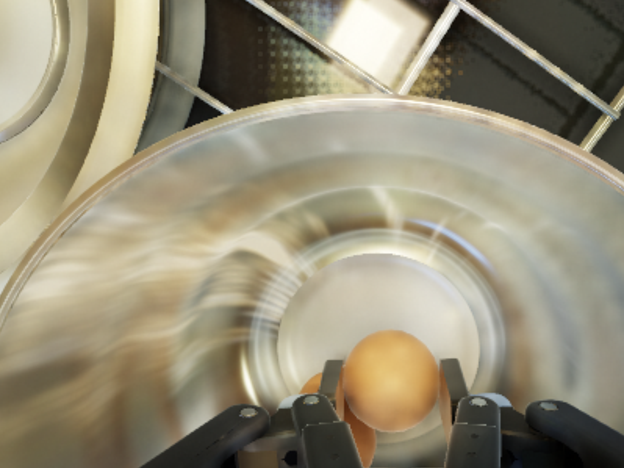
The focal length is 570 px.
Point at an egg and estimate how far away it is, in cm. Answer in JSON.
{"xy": [379, 367], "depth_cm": 19.5}
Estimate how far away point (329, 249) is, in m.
0.240
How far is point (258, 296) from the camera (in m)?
0.244
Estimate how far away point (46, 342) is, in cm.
15.1
